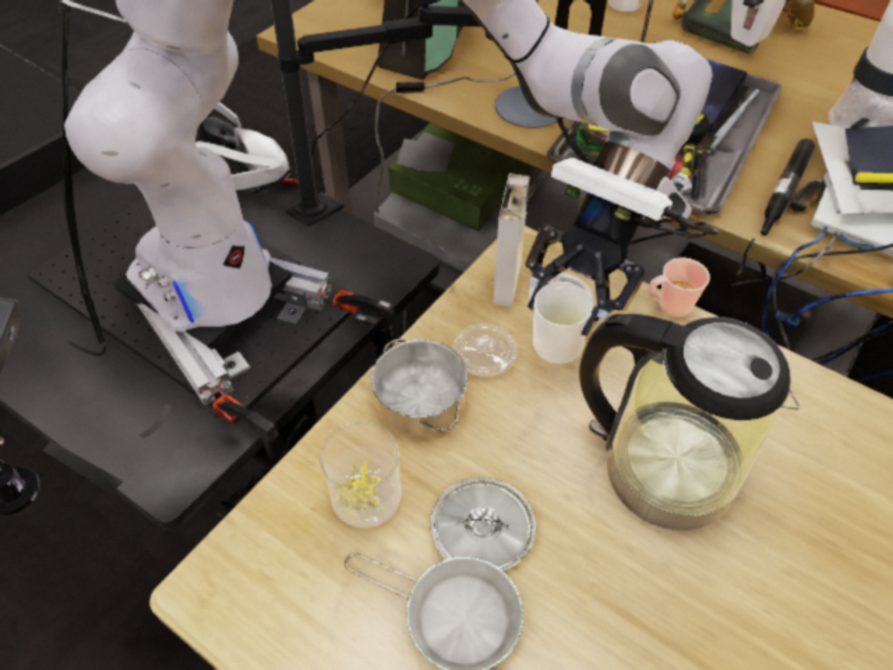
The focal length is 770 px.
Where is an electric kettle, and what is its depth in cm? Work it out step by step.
Location: (734, 391)
Endpoints: (586, 343), (753, 461)
Apparent span = √((753 − 586)² + (461 − 343)²) = 204 px
Physical span ≈ 20.8 cm
Distance = focal length × physical span ÷ apparent span = 770 × 20.8 ÷ 204 = 78.5 cm
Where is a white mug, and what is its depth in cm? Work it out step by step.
Location: (551, 344)
Endpoints: (549, 361), (569, 281)
Apparent span = √((569 − 549)² + (361 − 281)²) = 82 px
Physical span ≈ 10.4 cm
Distance = focal length × physical span ÷ apparent span = 770 × 10.4 ÷ 82 = 97.7 cm
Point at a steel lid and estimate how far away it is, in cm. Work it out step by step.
Location: (462, 512)
Endpoints: (432, 511), (535, 532)
Apparent span = √((535 − 432)² + (532 − 511)²) = 105 px
Physical span ≈ 12.1 cm
Distance = focal length × physical span ÷ apparent span = 770 × 12.1 ÷ 105 = 88.7 cm
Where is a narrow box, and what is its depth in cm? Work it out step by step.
Location: (504, 281)
Endpoints: (502, 305), (517, 174)
Apparent span = √((517 − 502)² + (305 − 174)²) = 132 px
Physical span ≈ 18.7 cm
Distance = focal length × physical span ÷ apparent span = 770 × 18.7 ÷ 132 = 109.1 cm
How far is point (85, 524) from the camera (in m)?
1.694
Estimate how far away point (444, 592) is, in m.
0.840
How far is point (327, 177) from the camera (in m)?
2.071
